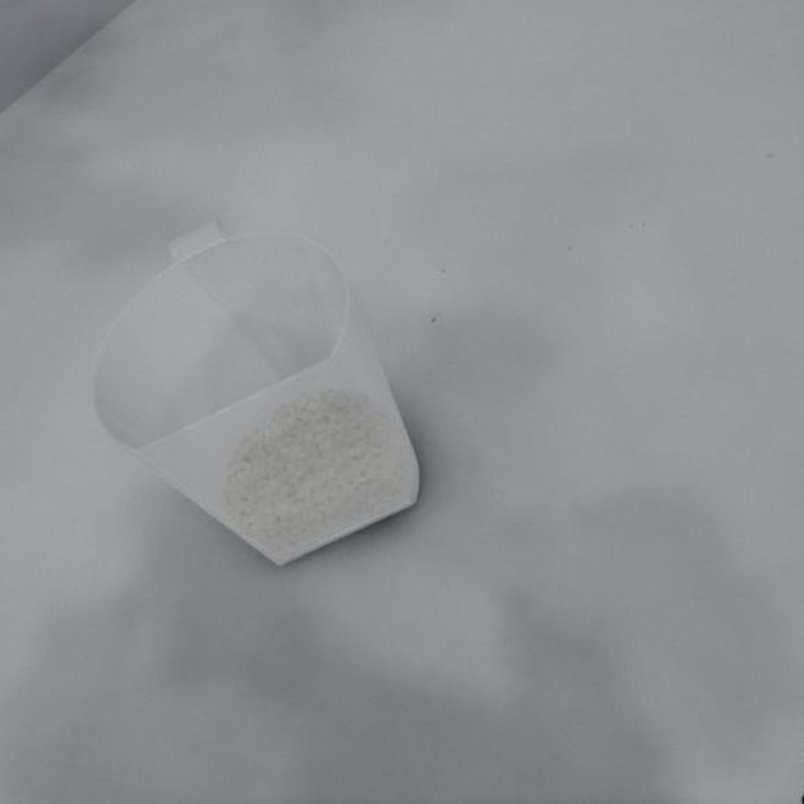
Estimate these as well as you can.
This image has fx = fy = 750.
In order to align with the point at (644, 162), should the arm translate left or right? Right.
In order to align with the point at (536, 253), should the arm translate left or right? Right.
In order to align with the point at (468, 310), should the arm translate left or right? Right.
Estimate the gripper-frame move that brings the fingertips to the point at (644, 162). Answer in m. 0.115 m right; 0.083 m up; 0.227 m forward.
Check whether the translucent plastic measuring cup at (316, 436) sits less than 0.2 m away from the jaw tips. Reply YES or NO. YES.
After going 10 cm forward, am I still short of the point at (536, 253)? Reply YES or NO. YES.
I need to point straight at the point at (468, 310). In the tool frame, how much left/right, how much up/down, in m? 0.047 m right; 0.029 m up.
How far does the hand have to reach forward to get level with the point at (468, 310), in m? Approx. 0.204 m.
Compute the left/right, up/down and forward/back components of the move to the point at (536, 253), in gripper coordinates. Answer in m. 0.072 m right; 0.049 m up; 0.212 m forward.
